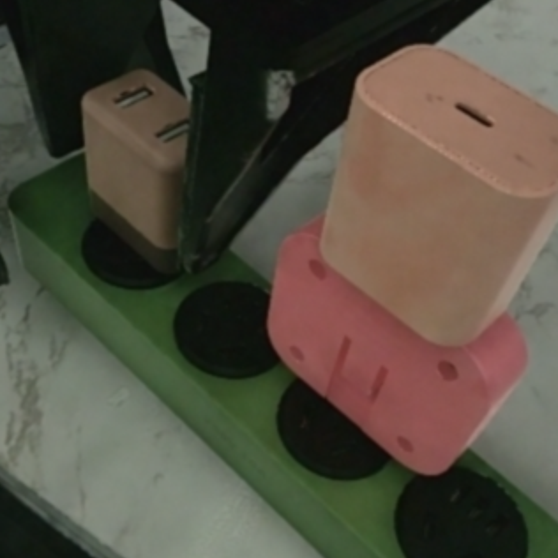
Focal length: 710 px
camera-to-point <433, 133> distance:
128 millimeters.
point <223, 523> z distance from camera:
210 millimeters.
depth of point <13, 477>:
212 millimeters.
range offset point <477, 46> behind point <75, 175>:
140 millimeters.
